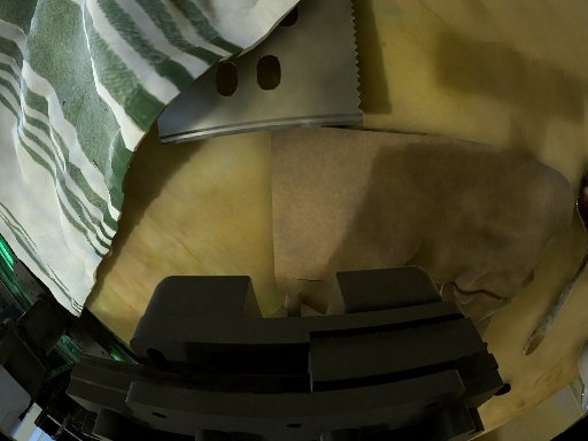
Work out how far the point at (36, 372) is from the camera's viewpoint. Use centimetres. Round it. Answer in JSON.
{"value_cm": 18}
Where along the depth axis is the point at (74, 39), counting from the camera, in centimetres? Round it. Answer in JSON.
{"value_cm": 9}
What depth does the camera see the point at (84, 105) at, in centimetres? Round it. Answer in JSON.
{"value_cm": 11}
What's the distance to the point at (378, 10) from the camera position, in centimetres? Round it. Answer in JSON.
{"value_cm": 9}
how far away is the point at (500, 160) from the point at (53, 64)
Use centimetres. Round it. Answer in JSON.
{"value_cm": 26}
